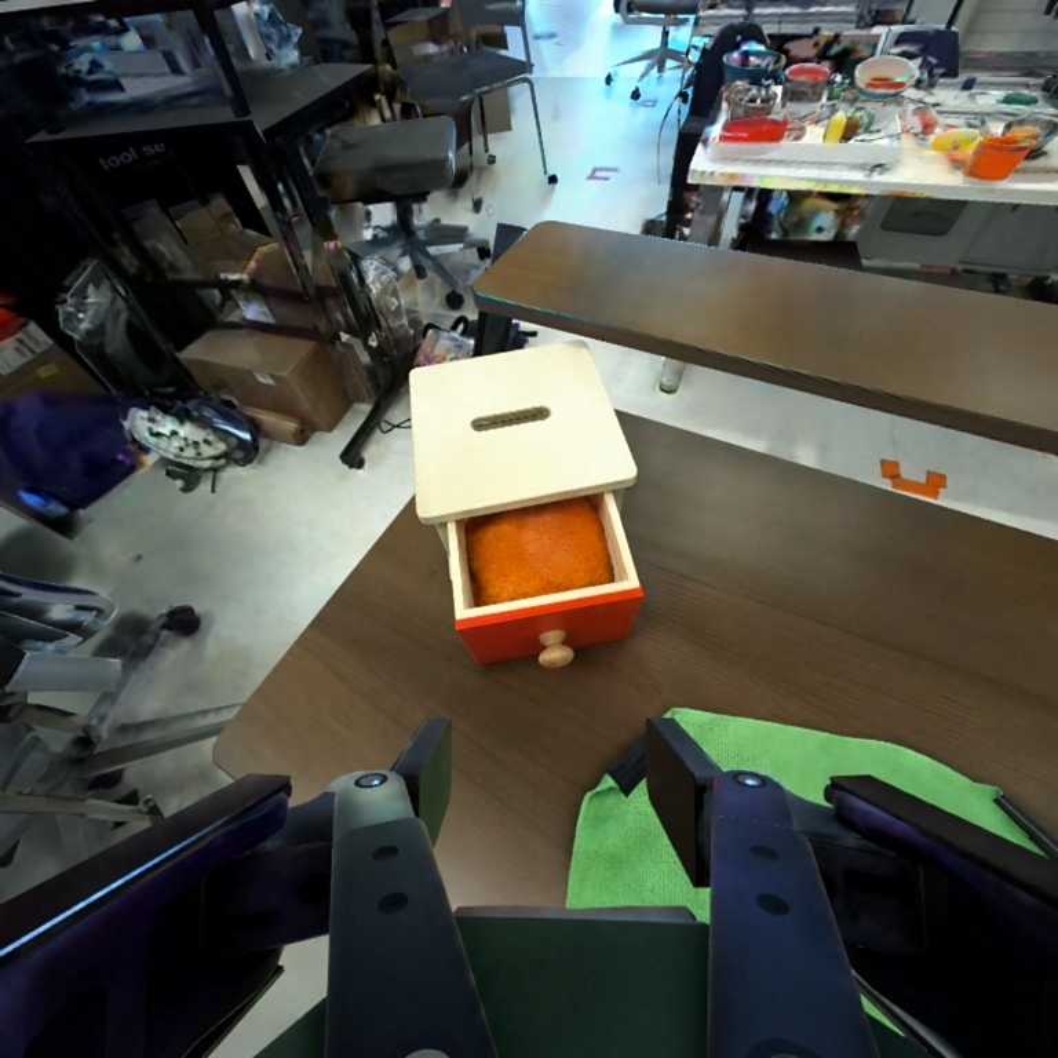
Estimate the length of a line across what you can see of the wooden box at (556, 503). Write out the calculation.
Actual size ≈ 13.4 cm
Endpoints: (435, 526), (623, 492)
Apparent size = sqrt((623 - 435)^2 + (526 - 492)^2) = 191 px
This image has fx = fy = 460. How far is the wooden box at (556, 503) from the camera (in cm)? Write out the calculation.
Distance = focal length * actual size / apparent size = 460 * 13.4 / 191 = 32.3 cm
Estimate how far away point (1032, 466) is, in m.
1.250
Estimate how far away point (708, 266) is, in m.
0.398
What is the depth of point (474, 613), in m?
0.275
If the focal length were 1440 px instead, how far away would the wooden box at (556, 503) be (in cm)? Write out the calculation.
Distance = focal length * actual size / apparent size = 1440 * 13.4 / 191 = 101.0 cm
